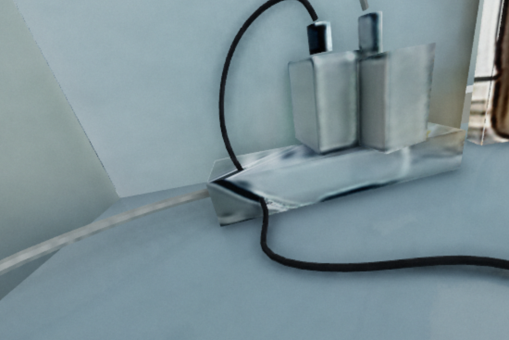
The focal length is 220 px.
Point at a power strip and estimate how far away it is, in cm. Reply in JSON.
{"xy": [360, 145], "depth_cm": 13.5}
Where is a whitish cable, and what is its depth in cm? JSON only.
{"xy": [39, 250], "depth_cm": 10.2}
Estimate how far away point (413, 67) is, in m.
0.105
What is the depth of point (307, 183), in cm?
12.9
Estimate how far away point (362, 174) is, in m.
0.133
